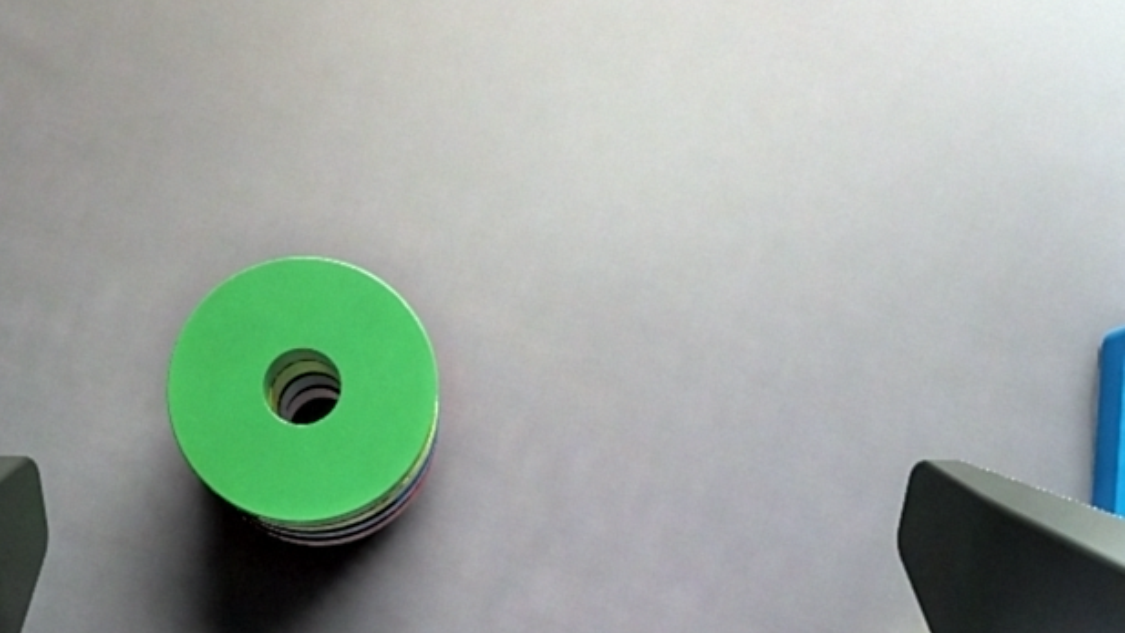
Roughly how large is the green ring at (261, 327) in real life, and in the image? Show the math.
Real size: about 5.1 cm
Edge pixels: (303, 257), (303, 543)
Size in the image = 543 - 257 = 286 px
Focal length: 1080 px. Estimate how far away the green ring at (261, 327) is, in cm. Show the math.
Depth = focal length * real size / size in the image = 1080 * 5.1 / 286 = 19.3 cm
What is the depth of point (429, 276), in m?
0.216
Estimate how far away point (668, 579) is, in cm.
20.6
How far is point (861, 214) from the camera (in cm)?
21.8
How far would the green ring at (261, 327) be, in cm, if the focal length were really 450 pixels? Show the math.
Depth = focal length * real size / size in the image = 450 * 5.1 / 286 = 8.0 cm
